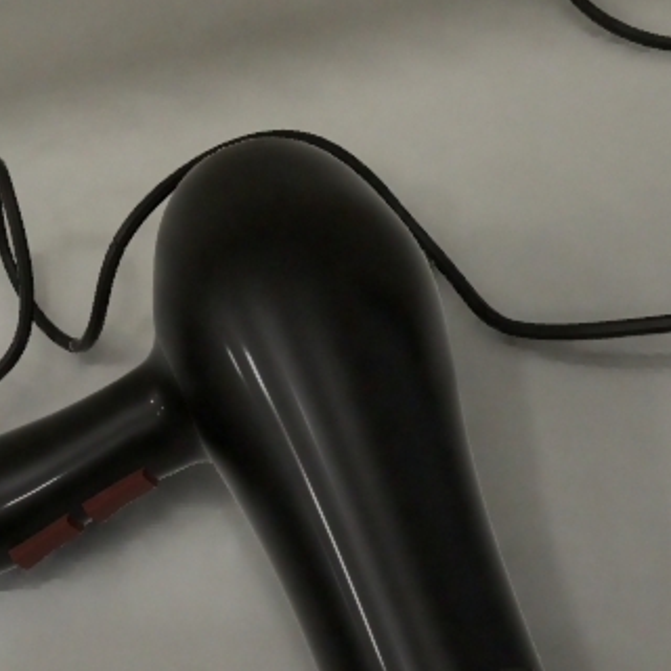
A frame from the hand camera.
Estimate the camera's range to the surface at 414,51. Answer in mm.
450 mm
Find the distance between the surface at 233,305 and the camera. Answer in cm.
24.8 cm
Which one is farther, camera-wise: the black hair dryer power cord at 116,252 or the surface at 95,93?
the surface at 95,93
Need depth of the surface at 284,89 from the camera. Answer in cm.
45.3 cm
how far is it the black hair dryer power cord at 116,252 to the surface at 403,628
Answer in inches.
6.5 in
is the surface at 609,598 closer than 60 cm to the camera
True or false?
true
